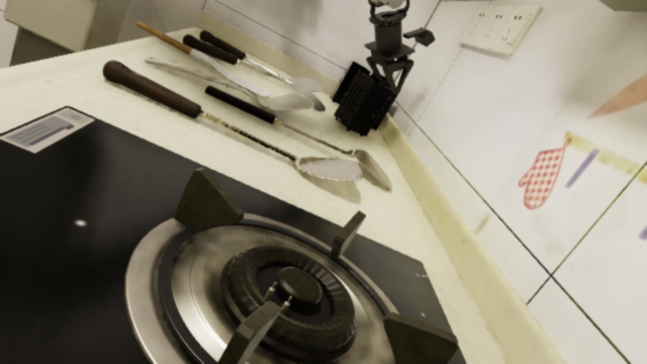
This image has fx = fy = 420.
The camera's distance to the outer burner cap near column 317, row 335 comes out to 28 cm.
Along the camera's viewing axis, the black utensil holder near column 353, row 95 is 104 cm out.
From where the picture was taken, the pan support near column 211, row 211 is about 33 cm away.
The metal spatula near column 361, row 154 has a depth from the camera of 74 cm.
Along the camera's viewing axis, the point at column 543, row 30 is 66 cm out.
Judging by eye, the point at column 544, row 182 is 51 cm from the camera.
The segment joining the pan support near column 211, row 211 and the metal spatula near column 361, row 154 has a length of 45 cm.
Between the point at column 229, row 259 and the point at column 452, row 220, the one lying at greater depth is the point at column 452, row 220.
